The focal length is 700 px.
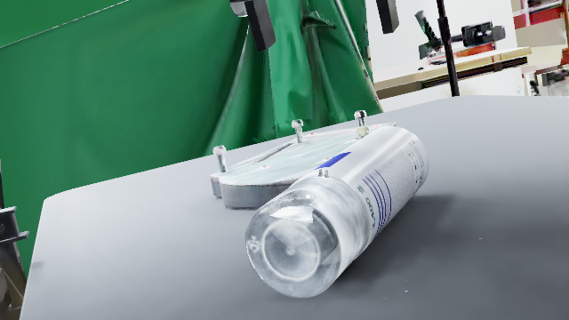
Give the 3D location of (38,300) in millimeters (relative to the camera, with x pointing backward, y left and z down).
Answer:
(-496, 175, 100)

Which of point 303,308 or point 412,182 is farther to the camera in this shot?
point 412,182

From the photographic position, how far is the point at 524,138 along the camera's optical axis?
71.1 centimetres

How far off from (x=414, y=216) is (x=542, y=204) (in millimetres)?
89

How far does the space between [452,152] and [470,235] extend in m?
0.28

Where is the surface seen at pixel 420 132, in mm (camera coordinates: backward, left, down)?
(-879, -172, -35)

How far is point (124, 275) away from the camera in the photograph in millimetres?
516

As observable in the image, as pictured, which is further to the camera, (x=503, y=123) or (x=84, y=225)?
(x=503, y=123)

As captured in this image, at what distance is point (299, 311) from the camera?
378mm

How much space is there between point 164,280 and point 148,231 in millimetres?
164

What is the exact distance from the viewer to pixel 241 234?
22.19 inches

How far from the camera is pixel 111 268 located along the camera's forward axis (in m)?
0.54

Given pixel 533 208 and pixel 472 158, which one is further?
pixel 472 158

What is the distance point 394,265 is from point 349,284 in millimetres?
33

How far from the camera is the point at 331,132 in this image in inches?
34.51

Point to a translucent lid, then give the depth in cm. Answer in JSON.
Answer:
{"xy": [308, 248], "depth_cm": 38.2}

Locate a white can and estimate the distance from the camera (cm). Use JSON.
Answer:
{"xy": [379, 166], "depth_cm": 46.6}

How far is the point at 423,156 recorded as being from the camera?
545 mm

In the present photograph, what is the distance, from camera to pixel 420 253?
430mm
